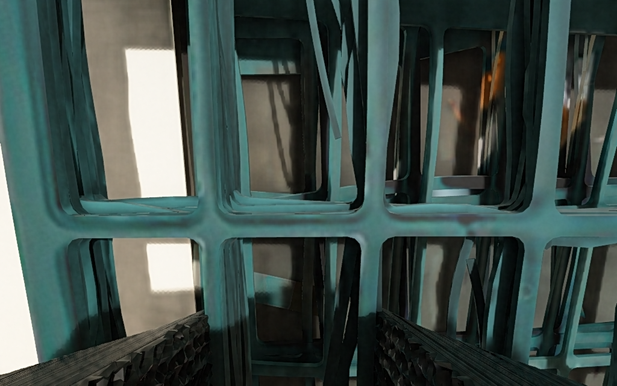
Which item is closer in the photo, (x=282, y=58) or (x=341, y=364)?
(x=341, y=364)

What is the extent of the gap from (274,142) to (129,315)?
0.385ft

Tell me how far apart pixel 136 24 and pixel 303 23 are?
0.240 feet

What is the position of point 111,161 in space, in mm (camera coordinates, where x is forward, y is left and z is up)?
(143, 92, 15)

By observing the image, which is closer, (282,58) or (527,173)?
(527,173)

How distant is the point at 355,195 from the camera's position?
0.484 feet

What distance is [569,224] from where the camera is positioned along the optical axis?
80 mm

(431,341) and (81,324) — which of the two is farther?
(81,324)

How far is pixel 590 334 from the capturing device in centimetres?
17.3

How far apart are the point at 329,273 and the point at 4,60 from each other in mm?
136

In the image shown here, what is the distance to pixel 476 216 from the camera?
8.0 cm

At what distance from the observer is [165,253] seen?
15.2 centimetres

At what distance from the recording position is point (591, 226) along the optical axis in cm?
8.0

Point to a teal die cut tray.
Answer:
(53, 174)

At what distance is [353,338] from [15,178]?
0.365 feet

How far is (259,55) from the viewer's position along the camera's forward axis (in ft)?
0.463

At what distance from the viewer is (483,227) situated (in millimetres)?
81

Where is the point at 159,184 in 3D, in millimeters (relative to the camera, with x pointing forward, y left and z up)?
(146, 71, 4)
